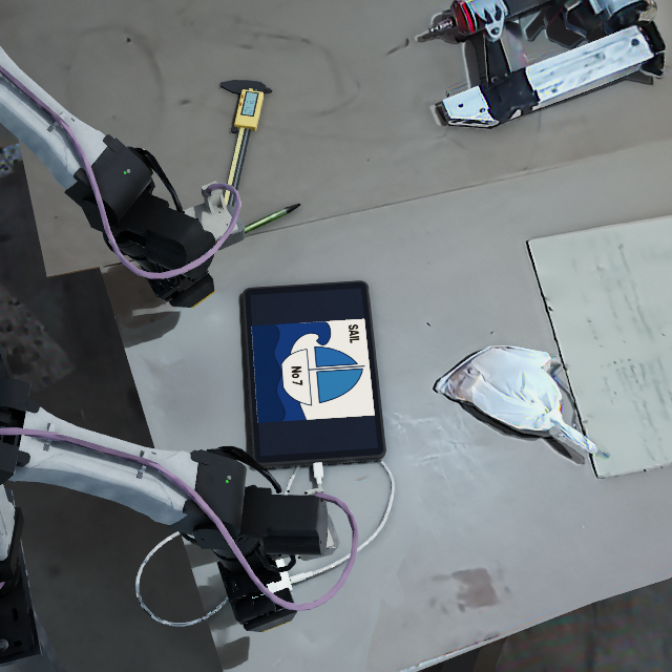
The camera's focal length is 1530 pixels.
> How far do you reckon the nail gun @ [575, 75] is from the white plastic bag @ [490, 385]?
1) 0.5 m
2) 0.3 m
1
> Tell me the distance from the camera to the yellow digital caliper @ [251, 118].
1) 2.1 m
2) 1.0 m
3) 0.2 m
4) 0.5 m
1
> I want to know how far the white plastic bag @ [490, 385] is from the camera.
1) 1.9 m
2) 1.2 m
1
> depth check: the point at [125, 462] beyond the black tablet @ [291, 412]?
1) Yes
2) No
2
> What's the distance between the point at [125, 462] and the yellow digital caliper @ [251, 118]?
1) 0.8 m
2) 0.5 m
1
